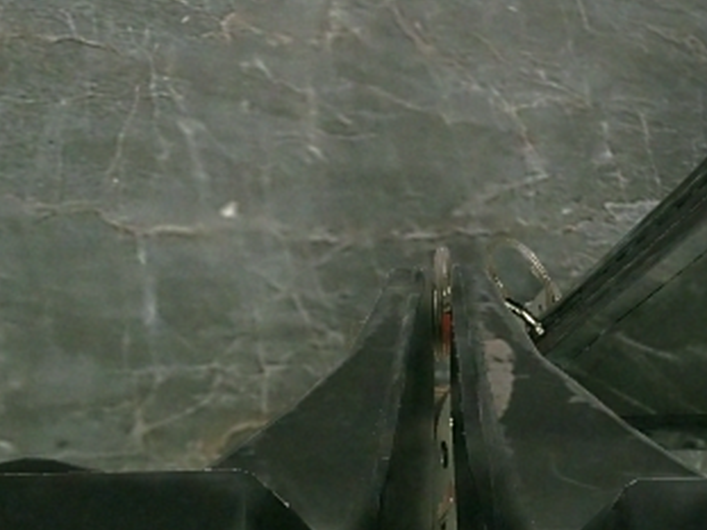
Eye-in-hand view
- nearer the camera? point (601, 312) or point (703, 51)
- Point (601, 312).
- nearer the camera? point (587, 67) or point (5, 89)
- Point (5, 89).
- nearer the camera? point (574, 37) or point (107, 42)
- Point (107, 42).
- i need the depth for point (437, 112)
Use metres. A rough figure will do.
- 0.31 m.
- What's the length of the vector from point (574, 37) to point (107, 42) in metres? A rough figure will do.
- 0.15 m.
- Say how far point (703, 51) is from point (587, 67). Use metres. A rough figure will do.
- 0.05 m.
